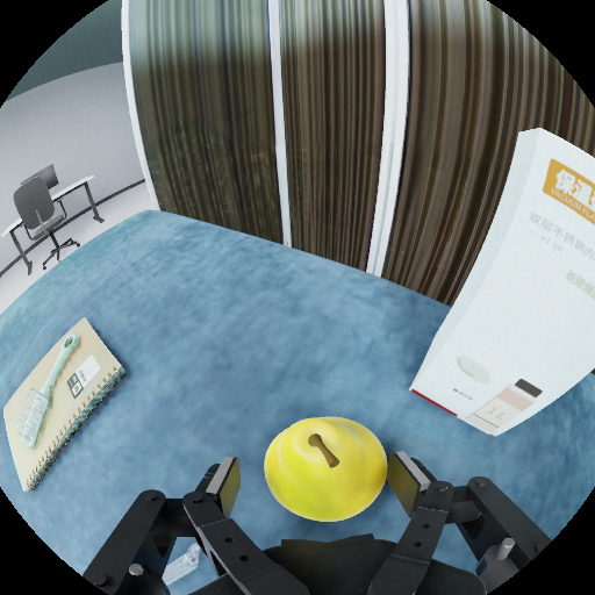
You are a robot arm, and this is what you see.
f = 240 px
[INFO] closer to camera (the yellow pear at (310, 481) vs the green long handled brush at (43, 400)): the yellow pear
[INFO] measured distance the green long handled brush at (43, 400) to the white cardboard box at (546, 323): 43.8 cm
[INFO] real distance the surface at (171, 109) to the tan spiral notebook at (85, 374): 74.5 cm
